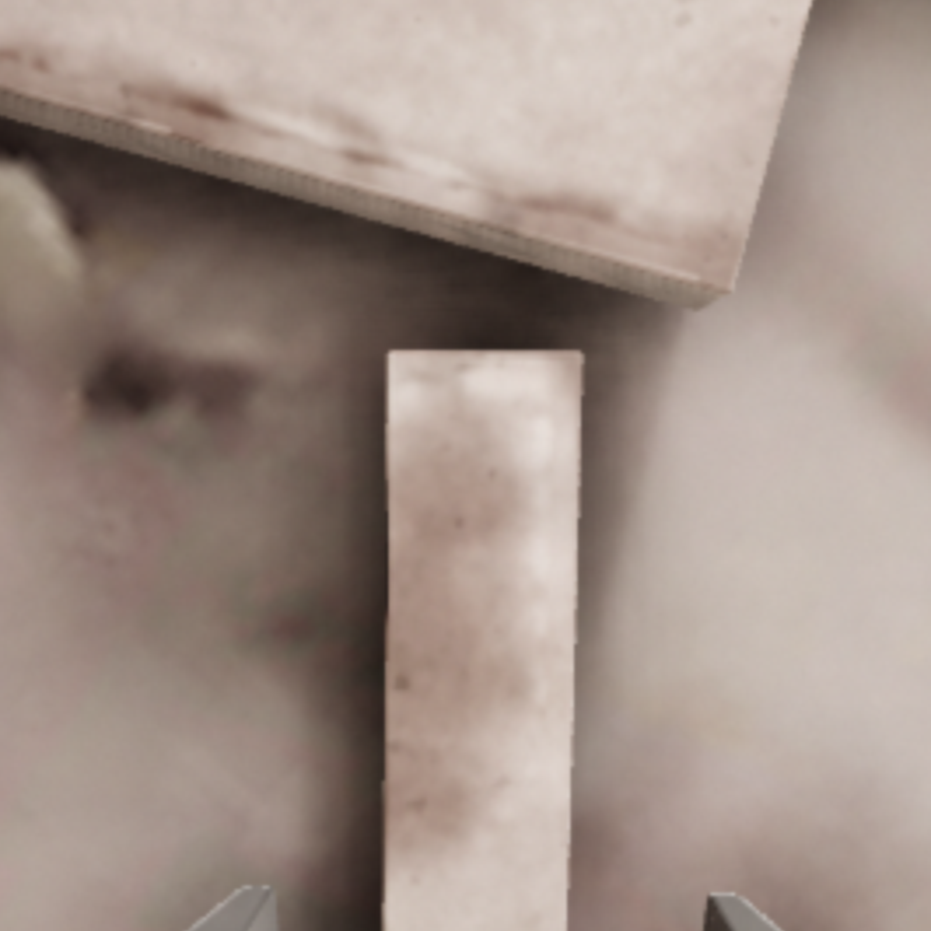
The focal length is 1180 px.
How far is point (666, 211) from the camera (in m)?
0.09
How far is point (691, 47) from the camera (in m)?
0.09
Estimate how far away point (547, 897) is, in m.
0.10
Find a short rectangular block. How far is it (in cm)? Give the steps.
Position in the image: (505, 705)
Edges: (385, 788), (570, 789)
Span in pixels = √((570 − 385)² + (789 − 788)²) = 185 px
Actual span ≈ 1.6 cm
Distance = focal length × actual span ÷ span in pixels = 1180 × 1.6 ÷ 185 = 10.2 cm
